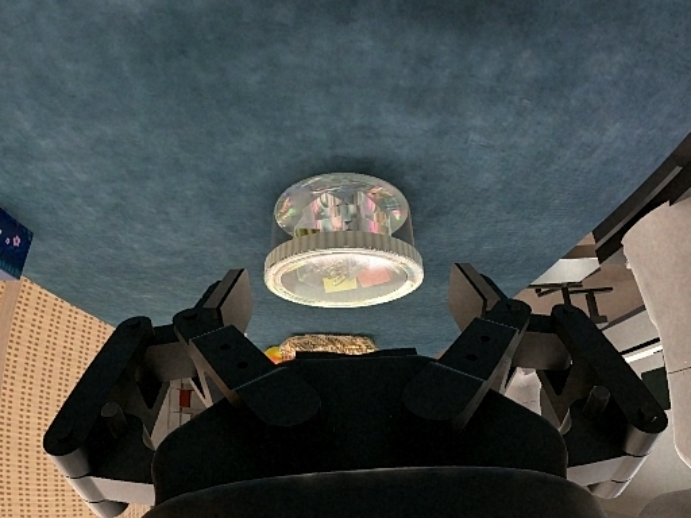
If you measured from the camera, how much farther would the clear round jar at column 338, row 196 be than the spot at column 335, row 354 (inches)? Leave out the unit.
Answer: 4.7
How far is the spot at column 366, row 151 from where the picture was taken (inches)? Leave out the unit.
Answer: 7.9
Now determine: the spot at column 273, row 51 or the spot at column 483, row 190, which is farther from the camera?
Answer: spot at column 483, row 190
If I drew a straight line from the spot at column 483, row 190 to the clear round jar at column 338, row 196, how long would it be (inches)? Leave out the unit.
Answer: 4.2
